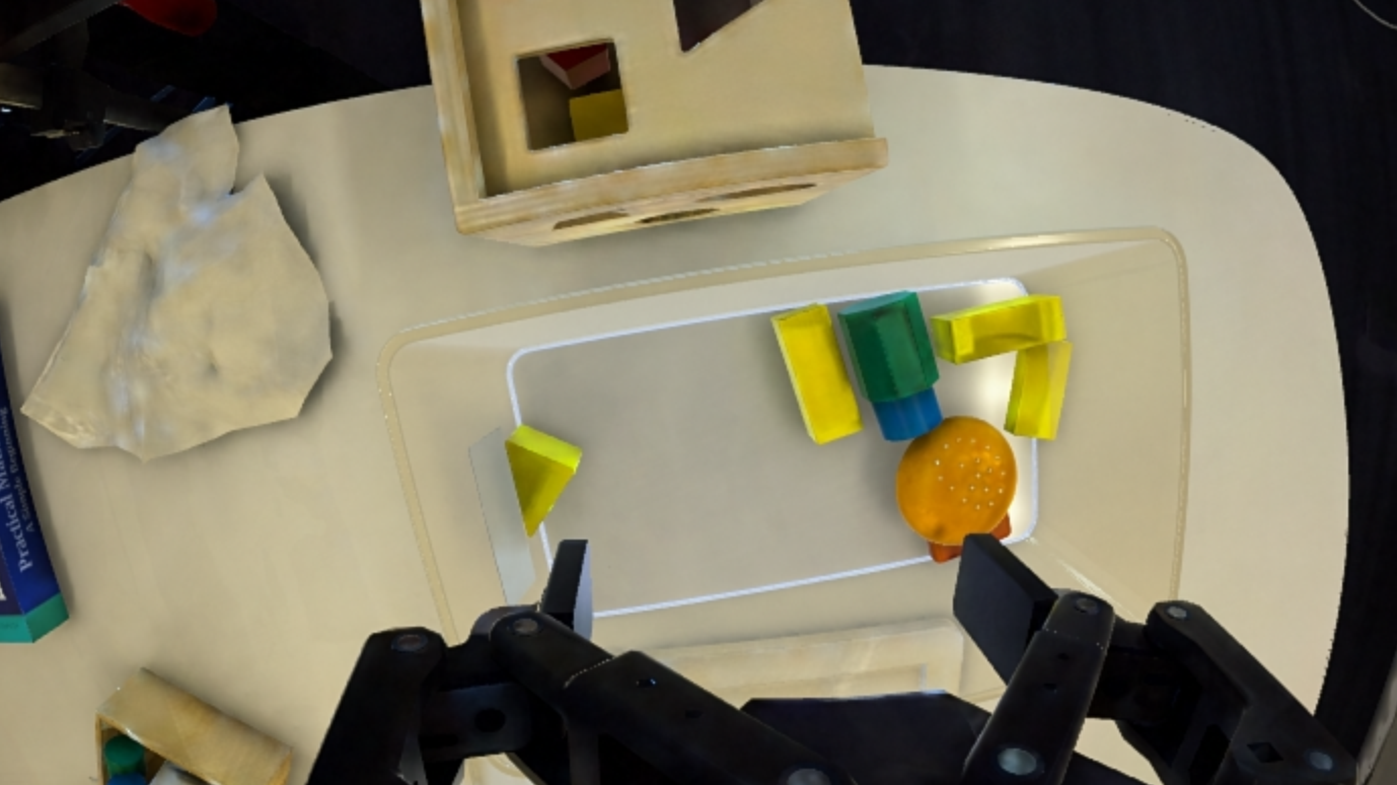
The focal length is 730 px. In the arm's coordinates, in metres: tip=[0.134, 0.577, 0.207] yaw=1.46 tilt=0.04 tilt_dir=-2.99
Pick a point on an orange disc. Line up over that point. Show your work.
Orange disc: at (933, 481)
Spot straight below the gripper: (709, 400)
Gap right in the picture ≈ 0.112 m
Gap up in the picture ≈ -0.034 m
Picture right, in the arm's axes = (cos(yaw), sin(yaw)) = (cos(1.46), sin(1.46)) = (0.111, 0.994)
Picture up, in the arm's axes = (-sin(yaw), cos(yaw)) = (-0.994, 0.111)
Move = gap right · picture right + gap up · picture up = 0.112 · (0.111, 0.994) + (-0.034) · (-0.994, 0.111) = (0.046, 0.108) m
Goal = tip + move = (0.134, 0.577) + (0.046, 0.108) = (0.180, 0.685) m
Distance to move = √(0.046² + 0.108²) = 0.117 m
Lined up before moving (within 0.02 m)? 0.117 ≥ 0.02, so no
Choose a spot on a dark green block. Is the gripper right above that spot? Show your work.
Dark green block: at (883, 337)
Spot straight below the gripper: (709, 400)
Gap right in the picture ≈ 0.078 m
Gap up in the picture ≈ 0.037 m
Picture right, in the arm's axes = (cos(yaw), sin(yaw)) = (cos(1.46), sin(1.46)) = (0.111, 0.994)
Picture up, in the arm's axes = (-sin(yaw), cos(yaw)) = (-0.994, 0.111)
Move = gap right · picture right + gap up · picture up = 0.078 · (0.111, 0.994) + 0.037 · (-0.994, 0.111) = (-0.028, 0.082) m
Goal = tip + move = (0.134, 0.577) + (-0.028, 0.082) = (0.106, 0.659) m
Distance to move = √((-0.028)² + 0.082²) = 0.087 m
Lined up (within 0.02 m)? 0.087 ≥ 0.02, so no
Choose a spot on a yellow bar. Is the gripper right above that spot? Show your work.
Yellow bar: at (799, 345)
Spot straight below the gripper: (709, 400)
Gap right in the picture ≈ 0.042 m
Gap up in the picture ≈ 0.031 m
Picture right, in the arm's axes = (cos(yaw), sin(yaw)) = (cos(1.46), sin(1.46)) = (0.111, 0.994)
Picture up, in the arm's axes = (-sin(yaw), cos(yaw)) = (-0.994, 0.111)
Move = gap right · picture right + gap up · picture up = 0.042 · (0.111, 0.994) + 0.031 · (-0.994, 0.111) = (-0.026, 0.045) m
Goal = tip + move = (0.134, 0.577) + (-0.026, 0.045) = (0.108, 0.622) m
Distance to move = √((-0.026)² + 0.045²) = 0.052 m
Lined up (within 0.02 m)? 0.052 ≥ 0.02, so no
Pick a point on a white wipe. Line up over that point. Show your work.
White wipe: at (155, 327)
Spot straight below the gripper: (709, 400)
Gap right in the picture ≈ -0.305 m
Gap up in the picture ≈ 0.051 m
Picture right, in the arm's axes = (cos(yaw), sin(yaw)) = (cos(1.46), sin(1.46)) = (0.111, 0.994)
Picture up, in the arm's axes = (-sin(yaw), cos(yaw)) = (-0.994, 0.111)
Move = gap right · picture right + gap up · picture up = -0.305 · (0.111, 0.994) + 0.051 · (-0.994, 0.111) = (-0.085, -0.298) m
Goal = tip + move = (0.134, 0.577) + (-0.085, -0.298) = (0.049, 0.279) m
Distance to move = √((-0.085)² + (-0.298)²) = 0.310 m
Lined up before moving (within 0.02 m)? 0.310 ≥ 0.02, so no
